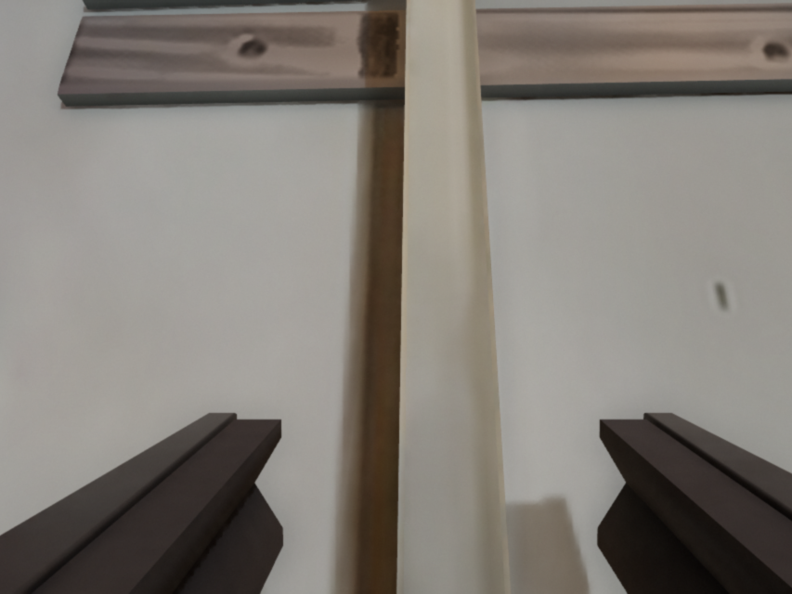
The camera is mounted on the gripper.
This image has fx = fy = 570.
Report the distance the loose pale wood strip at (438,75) lies ahead of the fingertips along the gripper's heading. 21 millimetres
What's the lateral misalignment of the point at (539,63) relative to the jaws? 32 millimetres right
please estimate depth for the point at (418,100) 110 millimetres
I need the approach-axis distance from the fingertips to the point at (245,80). 76 millimetres
